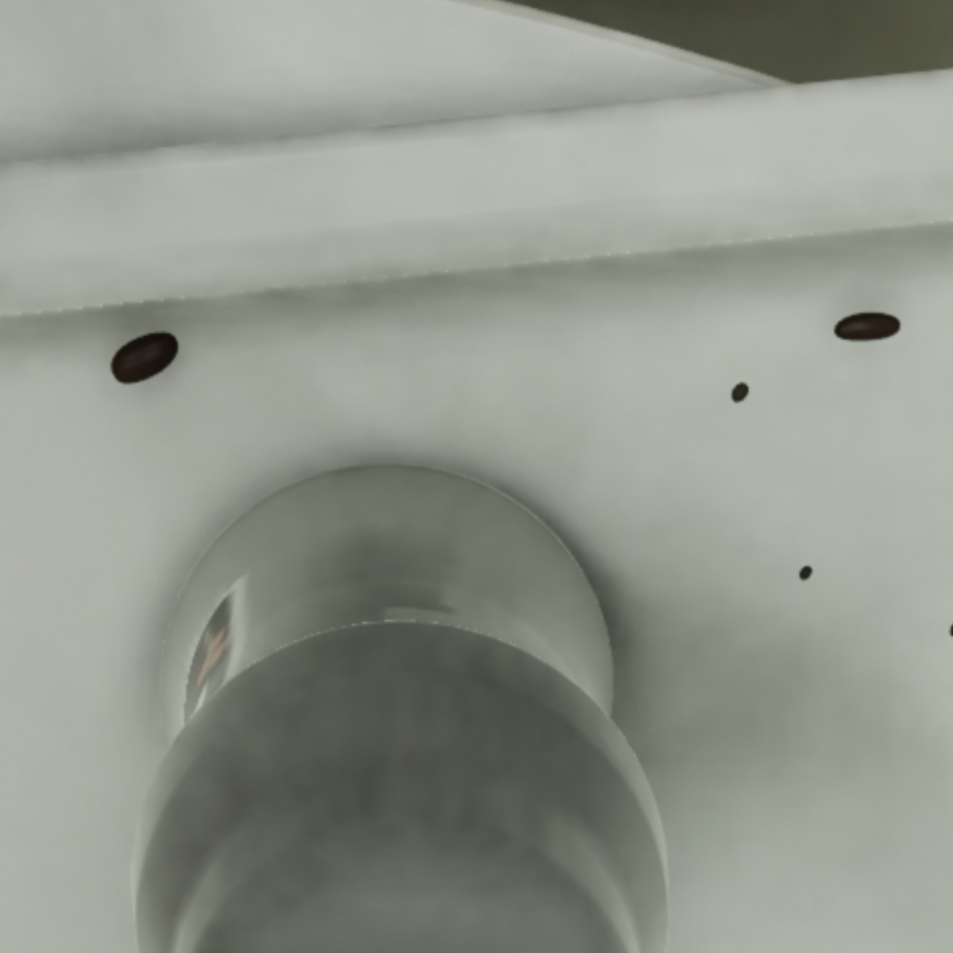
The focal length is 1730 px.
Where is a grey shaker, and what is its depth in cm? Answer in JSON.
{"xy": [430, 911], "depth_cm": 9.9}
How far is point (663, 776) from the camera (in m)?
0.173
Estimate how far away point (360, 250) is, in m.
0.141
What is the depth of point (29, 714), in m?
0.171
